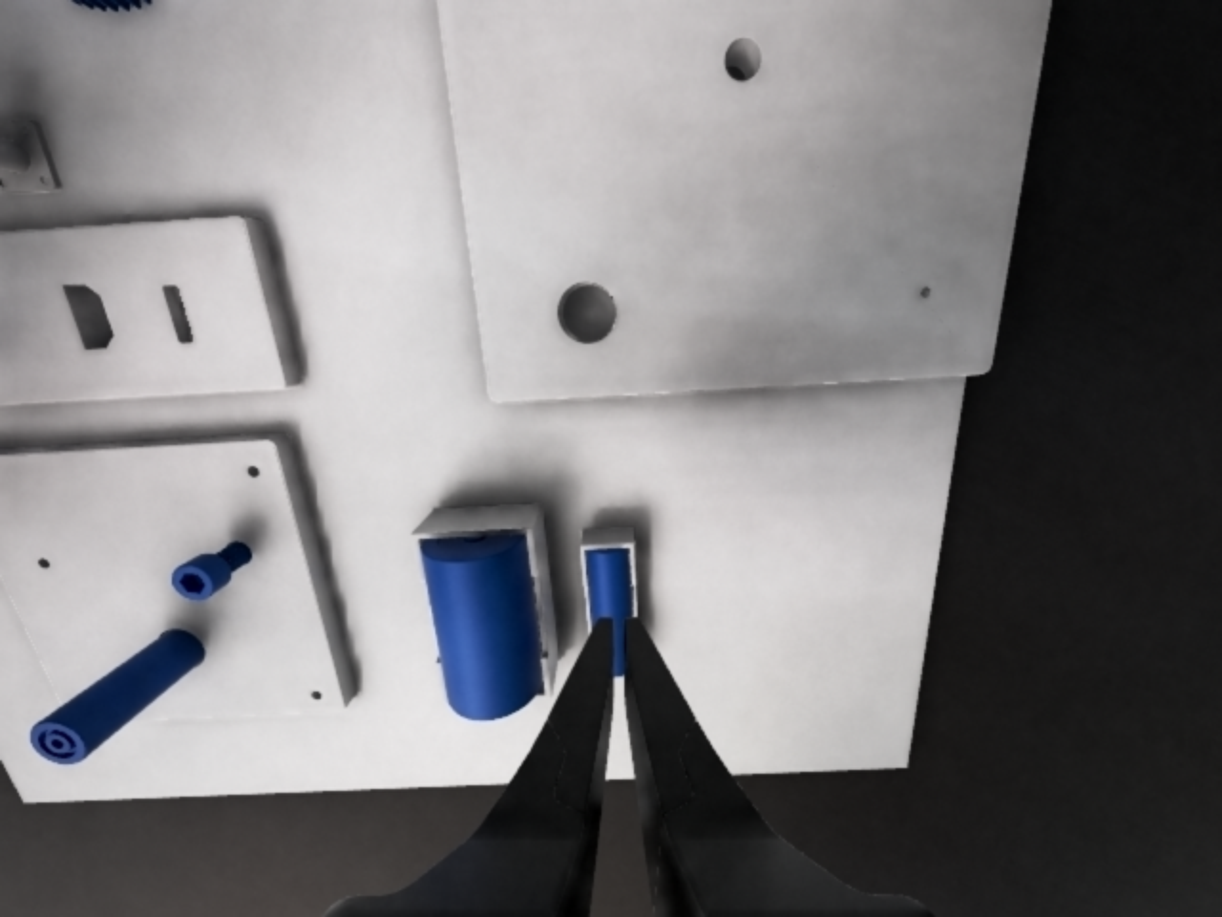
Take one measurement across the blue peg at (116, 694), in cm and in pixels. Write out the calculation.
True span ≈ 1.6 cm
Edges: (104, 676), (133, 717)
Apparent span = sqrt((133 - 104)^2 + (717 - 676)^2) = 50 px
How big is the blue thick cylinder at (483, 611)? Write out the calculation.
True span ≈ 5.9 cm
Edges: (472, 536), (499, 717)
Apparent span = sqrt((499 - 472)^2 + (717 - 536)^2) = 183 px
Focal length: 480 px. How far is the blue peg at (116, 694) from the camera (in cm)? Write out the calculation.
Depth = focal length * true span / apparent span = 480 * 1.6 / 50 = 15.4 cm
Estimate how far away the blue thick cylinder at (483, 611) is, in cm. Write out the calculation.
Depth = focal length * true span / apparent span = 480 * 5.9 / 183 = 15.5 cm
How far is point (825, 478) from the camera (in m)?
0.165
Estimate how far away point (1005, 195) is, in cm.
12.8
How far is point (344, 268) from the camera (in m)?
0.147
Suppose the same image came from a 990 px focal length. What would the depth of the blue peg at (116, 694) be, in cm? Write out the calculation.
Depth = focal length * true span / apparent span = 990 * 1.6 / 50 = 31.7 cm
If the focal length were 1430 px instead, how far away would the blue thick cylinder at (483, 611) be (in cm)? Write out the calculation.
Depth = focal length * true span / apparent span = 1430 * 5.9 / 183 = 46.1 cm
